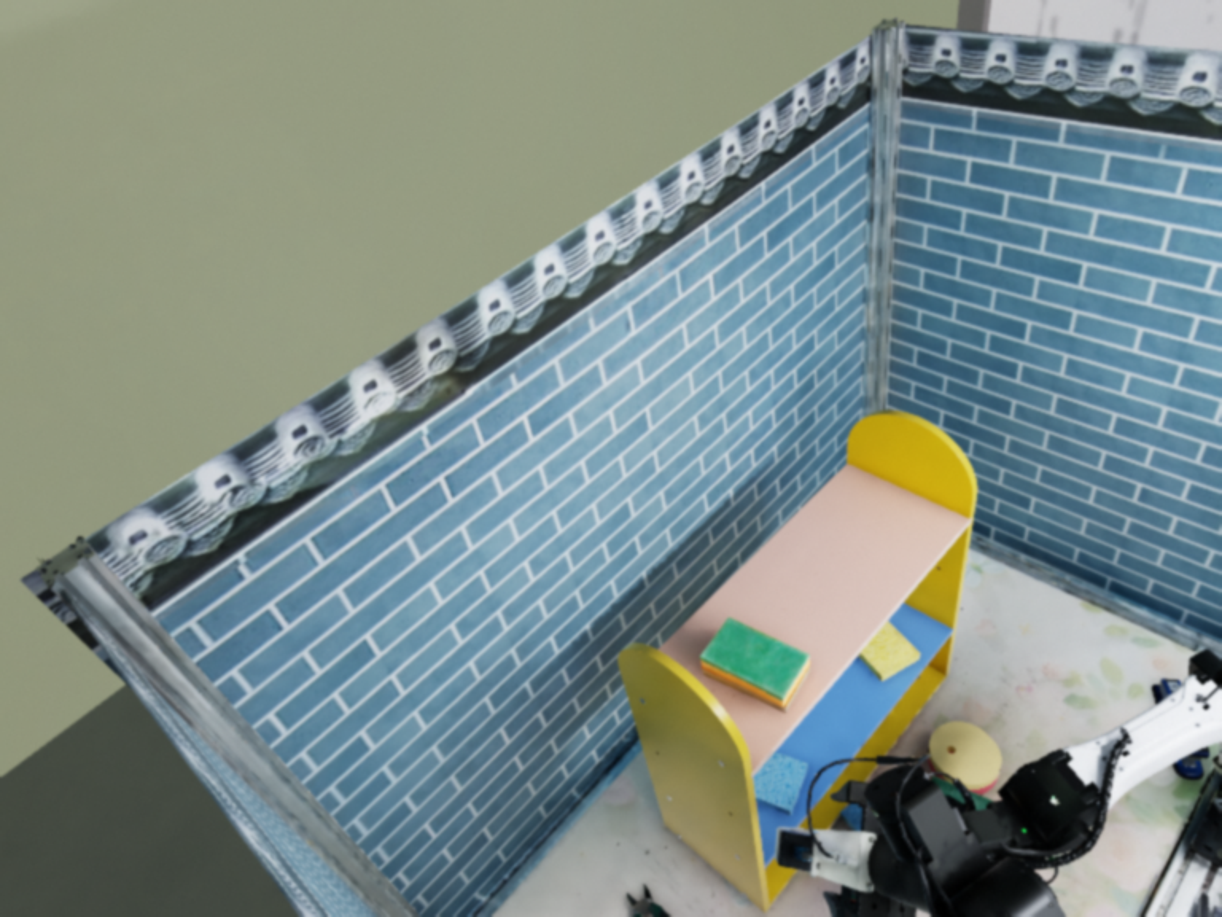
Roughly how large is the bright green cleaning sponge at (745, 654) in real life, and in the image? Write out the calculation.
True size ≈ 11.6 cm
Edge pixels: (712, 638), (798, 682)
Apparent size = √((798 - 712)² + (682 - 638)²) = 97 px
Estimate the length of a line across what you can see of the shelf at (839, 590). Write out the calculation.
True size ≈ 69.3 cm
Edge pixels: (663, 820), (954, 442)
Apparent size = √((954 - 663)² + (820 - 442)²) = 477 px
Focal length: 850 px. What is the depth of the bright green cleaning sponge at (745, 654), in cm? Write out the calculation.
Depth = focal length × true size / apparent size = 850 × 11.6 / 97 = 101.6 cm
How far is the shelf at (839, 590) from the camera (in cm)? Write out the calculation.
Depth = focal length × true size / apparent size = 850 × 69.3 / 477 = 123.5 cm
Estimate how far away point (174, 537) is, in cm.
74.1
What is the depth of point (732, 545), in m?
1.498
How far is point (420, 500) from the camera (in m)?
0.931
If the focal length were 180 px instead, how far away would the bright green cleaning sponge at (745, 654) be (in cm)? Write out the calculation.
Depth = focal length × true size / apparent size = 180 × 11.6 / 97 = 21.5 cm
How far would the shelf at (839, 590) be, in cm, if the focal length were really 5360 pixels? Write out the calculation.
Depth = focal length × true size / apparent size = 5360 × 69.3 / 477 = 778.7 cm
